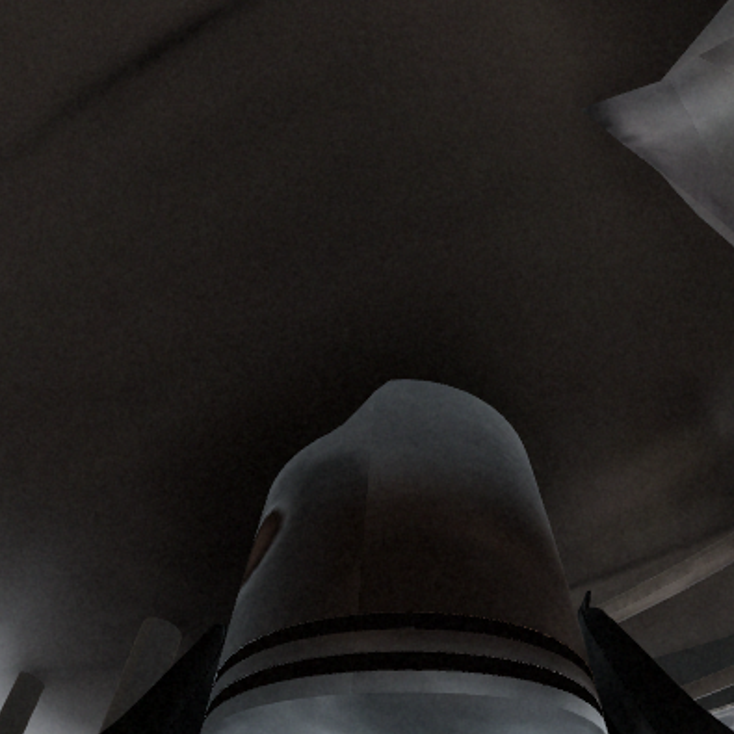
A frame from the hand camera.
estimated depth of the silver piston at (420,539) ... 2.9 inches
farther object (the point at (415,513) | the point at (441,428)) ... The point at (441,428)
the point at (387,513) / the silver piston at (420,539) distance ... 0.3 inches
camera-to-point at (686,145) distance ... 3.0 inches
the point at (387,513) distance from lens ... 3.1 inches
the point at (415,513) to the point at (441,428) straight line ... 1.0 inches
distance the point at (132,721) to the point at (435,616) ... 1.8 inches
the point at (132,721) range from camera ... 2.4 inches
